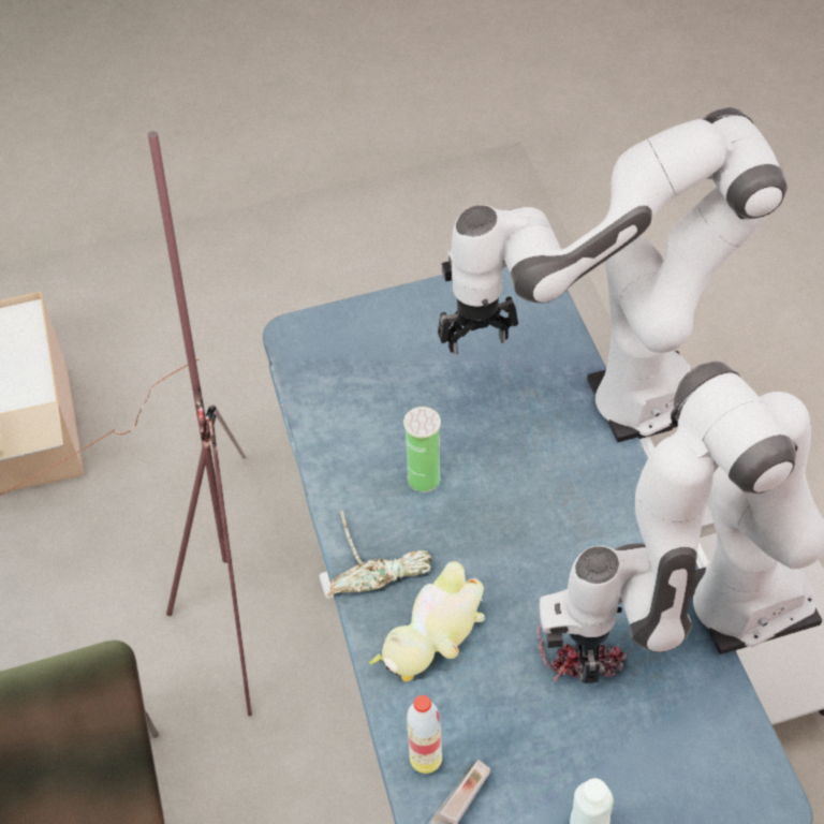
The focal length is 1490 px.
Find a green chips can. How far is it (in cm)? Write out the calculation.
Position in the image: (423, 459)
Edges: (407, 461), (439, 460)
Size in the image = √((439 - 407)² + (461 - 460)²) = 32 px
True size ≈ 6.2 cm
Depth = focal length · true size / size in the image = 1490 · 6.2 / 32 = 288.7 cm
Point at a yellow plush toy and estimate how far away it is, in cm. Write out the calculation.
Position in the image: (455, 604)
Edges: (399, 674), (473, 578)
Size in the image = √((473 - 399)² + (674 - 578)²) = 121 px
True size ≈ 21.8 cm
Depth = focal length · true size / size in the image = 1490 · 21.8 / 121 = 268.4 cm
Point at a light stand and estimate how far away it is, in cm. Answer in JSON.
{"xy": [187, 334], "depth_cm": 295.5}
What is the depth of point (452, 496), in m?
2.940
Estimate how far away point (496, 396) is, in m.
3.084
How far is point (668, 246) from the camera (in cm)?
269.6
